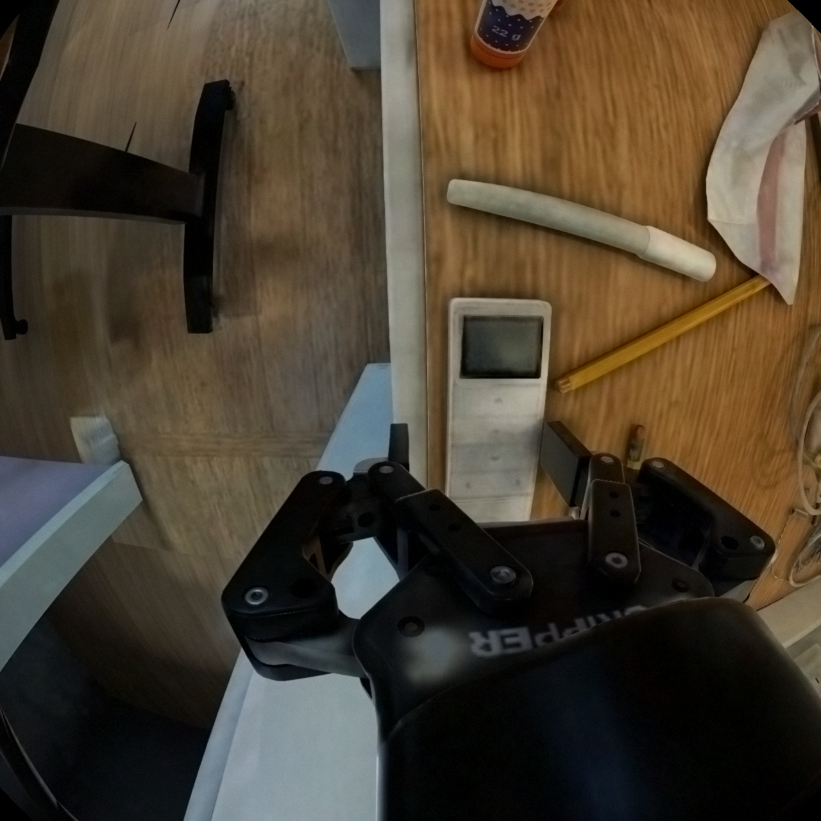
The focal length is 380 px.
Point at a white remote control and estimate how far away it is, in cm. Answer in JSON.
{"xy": [483, 433], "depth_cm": 16.9}
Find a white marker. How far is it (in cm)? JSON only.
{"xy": [545, 205], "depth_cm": 13.5}
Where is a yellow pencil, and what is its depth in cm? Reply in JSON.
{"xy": [603, 367], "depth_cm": 16.5}
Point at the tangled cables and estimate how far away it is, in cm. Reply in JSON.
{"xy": [817, 471], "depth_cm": 14.7}
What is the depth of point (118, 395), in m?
0.945
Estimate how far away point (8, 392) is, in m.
0.930
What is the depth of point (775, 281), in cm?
14.4
